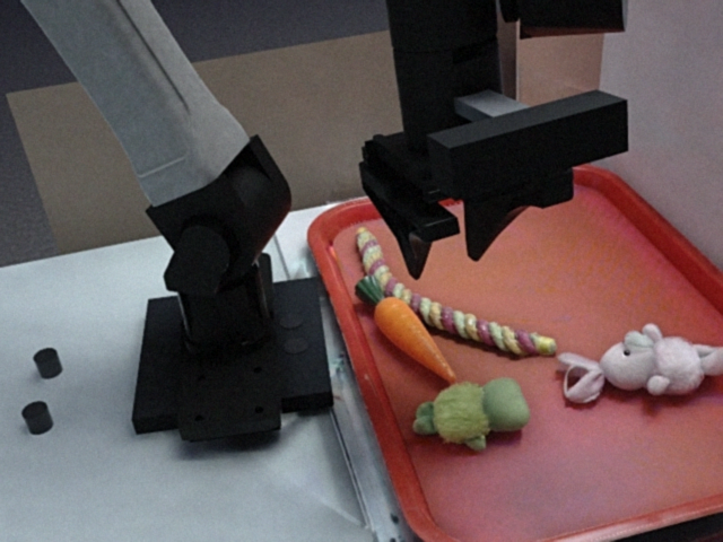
Operator: Roughly how far is the point at <531, 224> from the plush bunny at <668, 366> in the actual scene in millimeters? Answer in a sentence.
Robot: In the real scene, the point at <531, 224> and the plush bunny at <668, 366> are separated by 236 mm, point to point.
Operator: Roughly how far is the point at <60, 47> from the orange toy carrot at <412, 338> in the actual scene in millimeters? Answer in a sentence.
Robot: In the real scene, the point at <60, 47> and the orange toy carrot at <412, 338> are separated by 301 mm, point to point.
Operator: Roughly how far is the point at <403, 435> from the point at <355, 229> in the actual scene in millimeters? Answer in a sentence.
Robot: In the real scene, the point at <403, 435> and the point at <355, 229> are separated by 260 mm, point to point.
Operator: Roughly how far is the point at <702, 454> from the point at <588, 220> in the actual scene in millimeters? Answer in a sentence.
Robot: In the real scene, the point at <702, 454> and the point at <588, 220> are separated by 278 mm, point to point.
